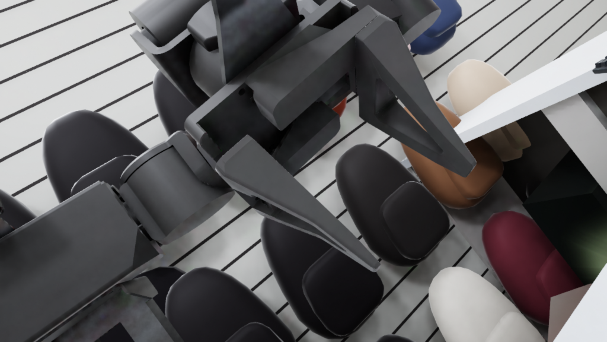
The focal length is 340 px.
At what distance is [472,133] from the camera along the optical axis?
114.7 centimetres

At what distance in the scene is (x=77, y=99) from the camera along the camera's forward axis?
1.24 meters

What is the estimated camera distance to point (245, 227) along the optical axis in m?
1.29

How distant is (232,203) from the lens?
4.267 feet

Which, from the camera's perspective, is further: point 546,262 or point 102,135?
point 546,262

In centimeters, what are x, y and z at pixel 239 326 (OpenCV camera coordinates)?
(-18.3, 44.7, 99.0)

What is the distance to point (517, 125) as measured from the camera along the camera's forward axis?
4.697ft

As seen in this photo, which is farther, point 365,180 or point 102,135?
point 365,180

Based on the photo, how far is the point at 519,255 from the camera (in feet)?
4.37

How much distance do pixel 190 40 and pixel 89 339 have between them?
497 millimetres

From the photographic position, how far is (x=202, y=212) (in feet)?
1.55

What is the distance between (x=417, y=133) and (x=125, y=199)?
1.303 feet

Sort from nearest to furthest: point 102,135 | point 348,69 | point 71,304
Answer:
point 348,69 → point 71,304 → point 102,135

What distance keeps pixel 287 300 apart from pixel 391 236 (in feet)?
1.34

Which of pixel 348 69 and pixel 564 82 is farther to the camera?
pixel 564 82

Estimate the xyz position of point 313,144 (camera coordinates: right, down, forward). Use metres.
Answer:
(0.006, -0.015, 0.201)

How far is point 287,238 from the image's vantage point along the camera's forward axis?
1.09 m

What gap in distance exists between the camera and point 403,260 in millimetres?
1219

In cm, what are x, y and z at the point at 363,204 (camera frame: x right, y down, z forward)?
(21.0, 11.8, 121.3)

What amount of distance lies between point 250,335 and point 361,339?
1.771 ft

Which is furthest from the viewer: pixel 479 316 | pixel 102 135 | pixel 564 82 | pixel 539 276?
pixel 539 276

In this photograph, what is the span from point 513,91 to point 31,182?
5.473ft

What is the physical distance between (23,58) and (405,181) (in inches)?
56.40
